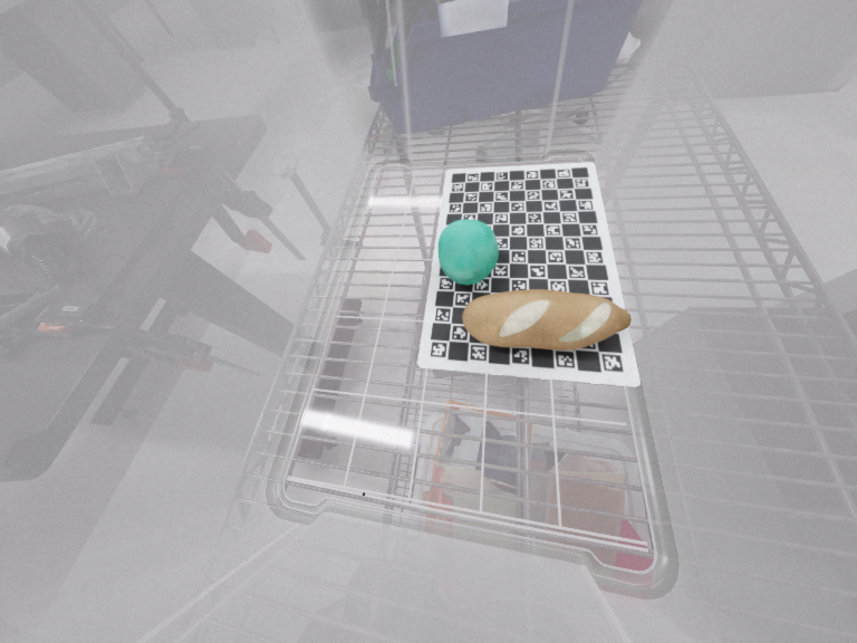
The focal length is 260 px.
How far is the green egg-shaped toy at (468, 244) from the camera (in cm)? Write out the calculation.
True size ≈ 6.4 cm
Edges: (468, 218), (468, 285)
Size in pixels = 285 - 218 = 67 px
Depth = focal length * true size / size in pixels = 260 * 6.4 / 67 = 24.8 cm
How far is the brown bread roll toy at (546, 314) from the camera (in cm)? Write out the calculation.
True size ≈ 5.1 cm
Edges: (546, 289), (546, 349)
Size in pixels = 349 - 289 = 60 px
Depth = focal length * true size / size in pixels = 260 * 5.1 / 60 = 22.1 cm
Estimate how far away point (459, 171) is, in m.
0.38
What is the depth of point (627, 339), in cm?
24.3
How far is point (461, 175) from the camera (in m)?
0.37
